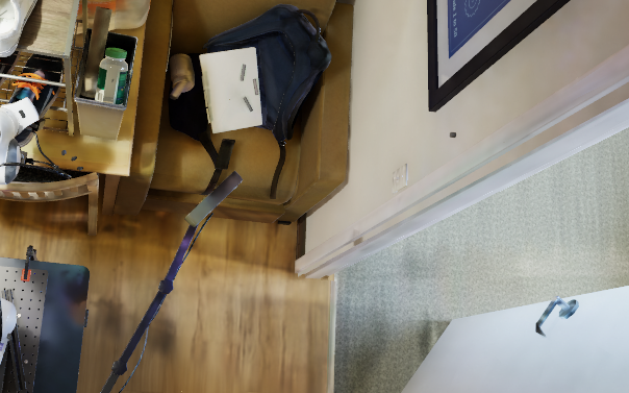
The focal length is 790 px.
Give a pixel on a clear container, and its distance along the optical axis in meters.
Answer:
(115, 91), 2.148 meters

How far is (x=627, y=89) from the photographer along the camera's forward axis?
1.34 metres

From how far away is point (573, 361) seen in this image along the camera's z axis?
2310 mm

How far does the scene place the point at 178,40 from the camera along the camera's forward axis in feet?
9.26

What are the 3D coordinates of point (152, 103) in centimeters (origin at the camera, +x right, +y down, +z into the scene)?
(-54.4, -31.1, 261.8)

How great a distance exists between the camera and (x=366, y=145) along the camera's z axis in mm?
2625

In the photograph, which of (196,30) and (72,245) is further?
(72,245)

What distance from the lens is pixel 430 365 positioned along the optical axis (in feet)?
10.70

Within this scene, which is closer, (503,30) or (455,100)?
(503,30)

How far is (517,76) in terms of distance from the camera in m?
1.70

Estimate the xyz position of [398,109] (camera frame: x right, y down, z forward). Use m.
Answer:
(0.248, -0.258, 2.365)

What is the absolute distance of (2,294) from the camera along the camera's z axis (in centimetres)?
219.0

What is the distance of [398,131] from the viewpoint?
2347 mm

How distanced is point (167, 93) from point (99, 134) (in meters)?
0.52

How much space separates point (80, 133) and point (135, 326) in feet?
3.16

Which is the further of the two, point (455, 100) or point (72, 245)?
point (72, 245)

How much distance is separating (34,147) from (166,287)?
810 millimetres

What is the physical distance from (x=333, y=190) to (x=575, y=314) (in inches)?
35.04
